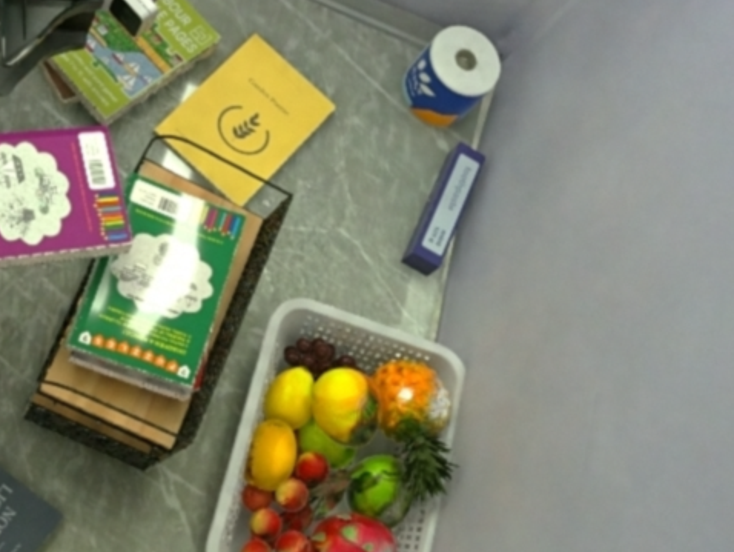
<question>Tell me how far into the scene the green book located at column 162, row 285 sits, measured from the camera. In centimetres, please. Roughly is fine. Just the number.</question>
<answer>112</answer>
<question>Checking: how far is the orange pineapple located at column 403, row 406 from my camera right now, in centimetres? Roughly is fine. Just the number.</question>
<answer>128</answer>
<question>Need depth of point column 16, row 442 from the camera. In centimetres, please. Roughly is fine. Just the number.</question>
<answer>124</answer>
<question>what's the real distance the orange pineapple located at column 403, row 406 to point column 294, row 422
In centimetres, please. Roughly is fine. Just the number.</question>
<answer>13</answer>
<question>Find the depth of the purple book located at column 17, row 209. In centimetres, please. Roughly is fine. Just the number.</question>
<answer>102</answer>
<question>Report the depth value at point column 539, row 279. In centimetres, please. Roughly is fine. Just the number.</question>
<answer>124</answer>
